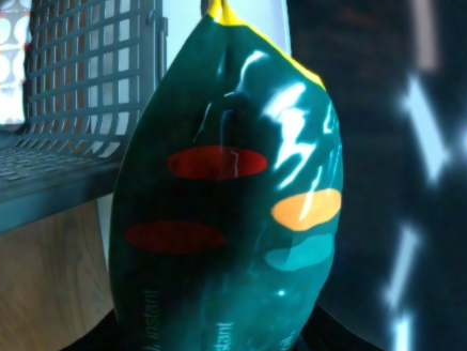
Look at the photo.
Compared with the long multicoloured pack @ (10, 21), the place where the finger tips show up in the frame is lower.
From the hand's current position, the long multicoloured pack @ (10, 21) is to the left.
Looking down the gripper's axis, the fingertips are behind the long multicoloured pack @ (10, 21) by 20.7 centimetres.
